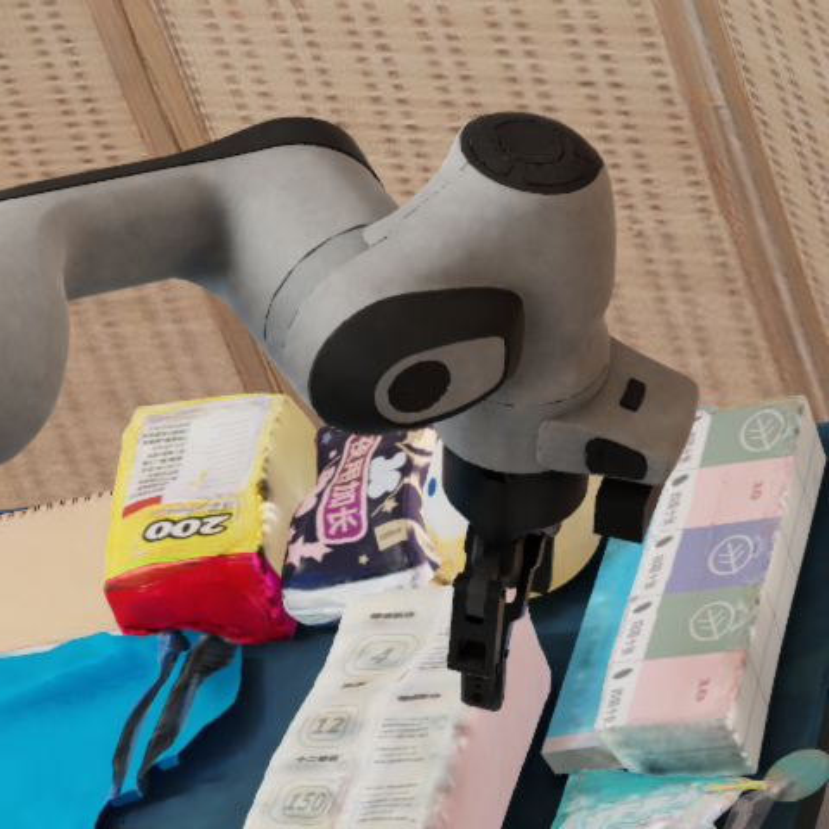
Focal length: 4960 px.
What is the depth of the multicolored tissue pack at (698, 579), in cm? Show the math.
Actual size ≈ 8.7 cm
Endpoints: (639, 566), (792, 600)
Apparent size = sqrt((792 - 639)^2 + (600 - 566)^2) = 157 px
Depth = focal length * actual size / apparent size = 4960 * 8.7 / 157 = 274.9 cm
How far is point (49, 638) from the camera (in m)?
2.980
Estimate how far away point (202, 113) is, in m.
3.775
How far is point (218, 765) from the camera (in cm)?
285.3
